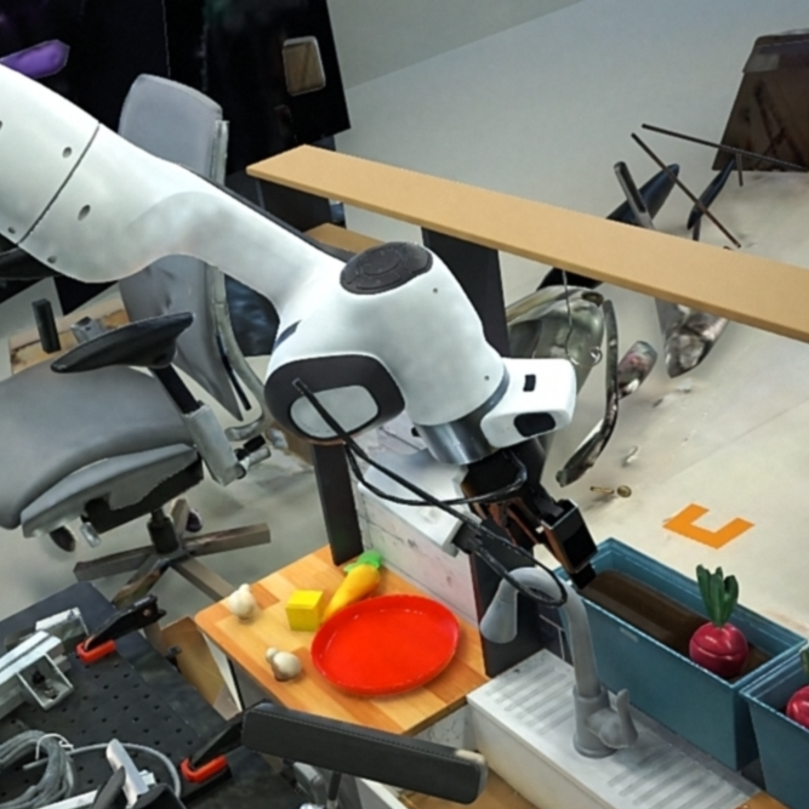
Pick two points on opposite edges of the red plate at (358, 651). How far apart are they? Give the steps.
True size ≈ 18.2 cm
Edge pixels: (311, 660), (459, 630)
Size in pixels = sqrt((459 - 311)^2 + (660 - 630)^2) = 151 px
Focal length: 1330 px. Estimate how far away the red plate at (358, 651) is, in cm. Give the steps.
Depth = focal length * true size / size in pixels = 1330 * 18.2 / 151 = 160.3 cm
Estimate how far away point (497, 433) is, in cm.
104.7
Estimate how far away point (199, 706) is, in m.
1.401
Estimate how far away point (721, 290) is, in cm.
99.8
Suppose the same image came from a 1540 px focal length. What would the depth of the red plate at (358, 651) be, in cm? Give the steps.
Depth = focal length * true size / size in pixels = 1540 * 18.2 / 151 = 185.6 cm
